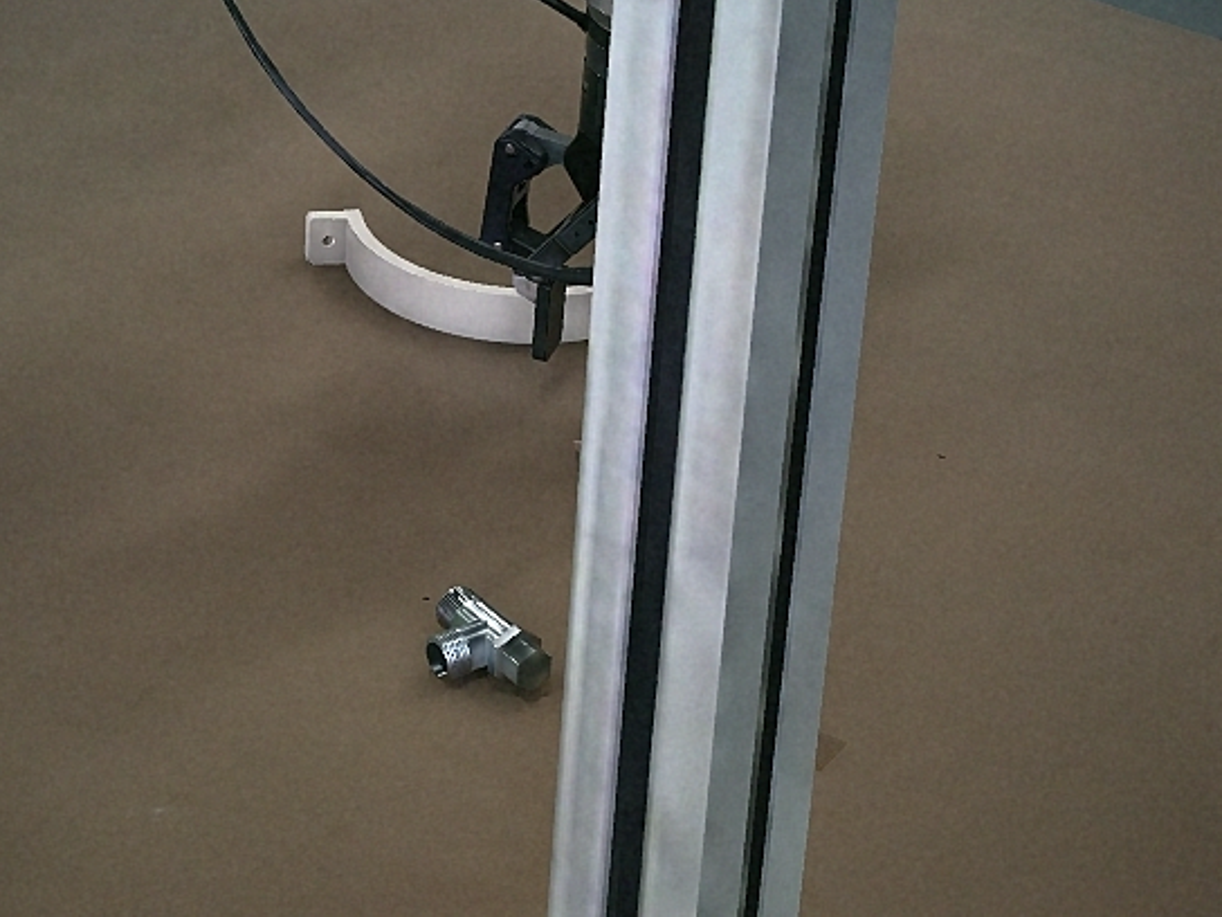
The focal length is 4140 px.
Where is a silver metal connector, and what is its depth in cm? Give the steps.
Position in the image: (515, 657)
Endpoints: (440, 632), (541, 643)
Apparent size = √((541 − 440)² + (643 − 632)²) = 102 px
Actual size ≈ 3.9 cm
Distance = focal length × actual size / apparent size = 4140 × 3.9 / 102 = 158.3 cm
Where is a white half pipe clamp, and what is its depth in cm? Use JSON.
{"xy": [349, 230], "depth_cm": 188.8}
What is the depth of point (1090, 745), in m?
1.596
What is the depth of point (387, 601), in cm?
165.9
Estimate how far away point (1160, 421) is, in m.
1.817
